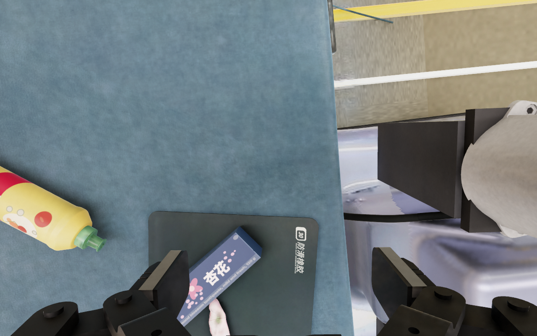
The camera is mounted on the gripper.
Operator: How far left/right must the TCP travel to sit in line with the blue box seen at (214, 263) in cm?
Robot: left: 8.2cm
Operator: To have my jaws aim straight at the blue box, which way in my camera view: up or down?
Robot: down
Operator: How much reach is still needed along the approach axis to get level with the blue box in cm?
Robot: 25.2cm
